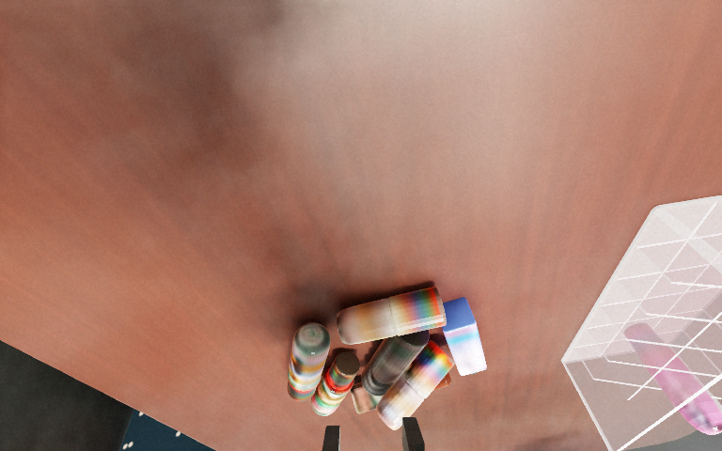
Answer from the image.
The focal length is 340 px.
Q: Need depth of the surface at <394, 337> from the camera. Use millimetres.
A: 208 millimetres
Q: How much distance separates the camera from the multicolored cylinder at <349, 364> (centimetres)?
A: 23.0 centimetres
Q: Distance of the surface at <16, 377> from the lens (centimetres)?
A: 24.3 centimetres
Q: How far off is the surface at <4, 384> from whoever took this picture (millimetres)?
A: 238 millimetres
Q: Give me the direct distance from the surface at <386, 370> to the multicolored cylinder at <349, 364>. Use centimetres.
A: 2.6 centimetres
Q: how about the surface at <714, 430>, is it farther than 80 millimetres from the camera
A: yes
